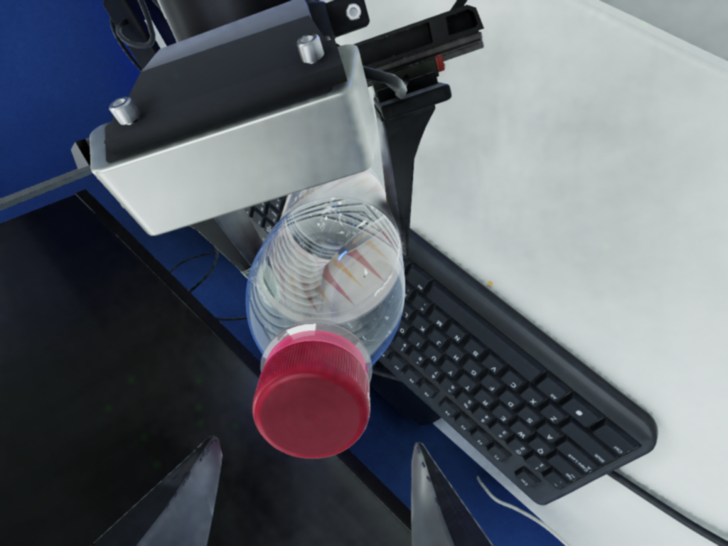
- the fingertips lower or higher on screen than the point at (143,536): Higher
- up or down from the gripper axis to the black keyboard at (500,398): Down
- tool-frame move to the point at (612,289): 17.1 centimetres right; 4.5 centimetres down; 17.8 centimetres forward
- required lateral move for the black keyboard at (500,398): Right
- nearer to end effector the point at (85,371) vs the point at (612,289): The point at (612,289)
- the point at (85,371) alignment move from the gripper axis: 21.9 centimetres left; 14.3 centimetres down
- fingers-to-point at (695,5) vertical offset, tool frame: 11.4 centimetres up
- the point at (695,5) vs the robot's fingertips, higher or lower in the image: Higher
